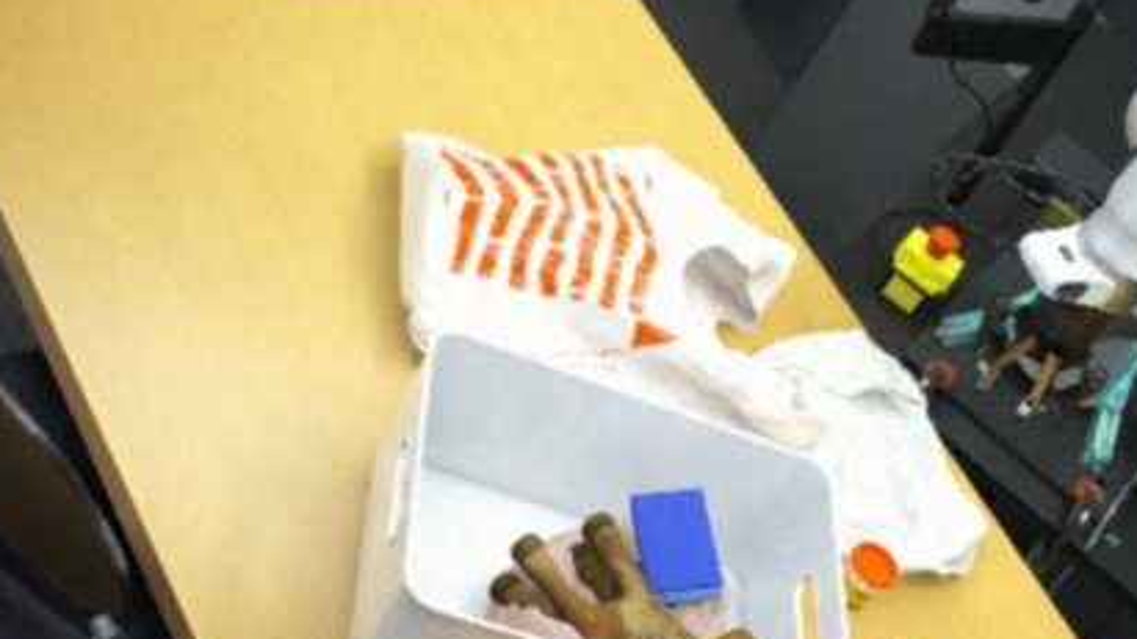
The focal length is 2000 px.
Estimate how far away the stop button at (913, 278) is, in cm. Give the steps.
Physical size ~ 10.9 cm
Edge pixels: (893, 304), (951, 232)
Apparent size = sqrt((951 - 893)**2 + (304 - 232)**2) = 92 px
Distance from the camera = focal length * physical size / apparent size = 2000 * 10.9 / 92 = 237.0 cm
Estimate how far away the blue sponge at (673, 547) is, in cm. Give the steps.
Physical size ~ 6.4 cm
Edge pixels: (639, 554), (713, 539)
Apparent size = sqrt((713 - 639)**2 + (554 - 539)**2) = 76 px
Distance from the camera = focal length * physical size / apparent size = 2000 * 6.4 / 76 = 168.4 cm
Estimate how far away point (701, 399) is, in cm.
188.9
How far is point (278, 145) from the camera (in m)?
1.95
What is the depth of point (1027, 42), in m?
2.35
